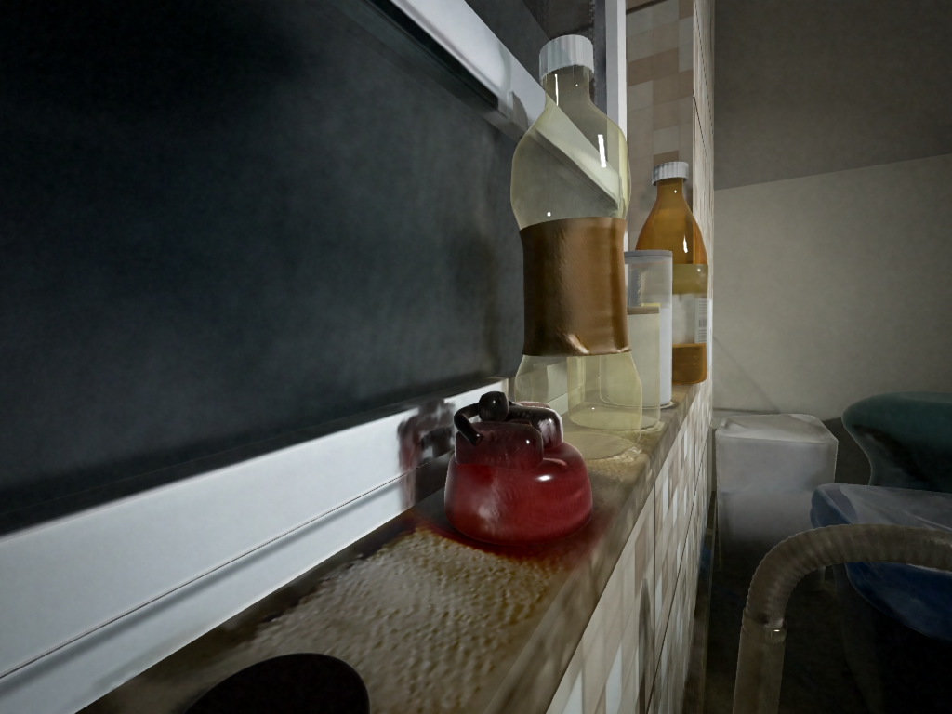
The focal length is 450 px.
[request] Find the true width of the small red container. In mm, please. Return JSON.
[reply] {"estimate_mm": 50}
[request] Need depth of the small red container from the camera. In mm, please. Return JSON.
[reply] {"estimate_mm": 149}
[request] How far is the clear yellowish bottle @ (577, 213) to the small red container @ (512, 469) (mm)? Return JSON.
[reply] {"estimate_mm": 135}
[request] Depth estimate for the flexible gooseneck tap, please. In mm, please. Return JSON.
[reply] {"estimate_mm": 188}
